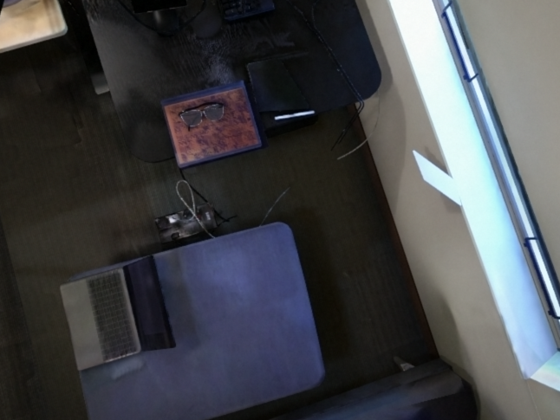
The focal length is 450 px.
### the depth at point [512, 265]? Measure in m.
1.27 meters

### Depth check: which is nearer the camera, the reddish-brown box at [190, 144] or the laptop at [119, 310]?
the reddish-brown box

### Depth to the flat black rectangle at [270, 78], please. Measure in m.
1.33 meters

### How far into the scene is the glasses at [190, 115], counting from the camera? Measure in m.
1.24 meters

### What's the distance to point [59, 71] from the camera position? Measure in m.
2.03 meters

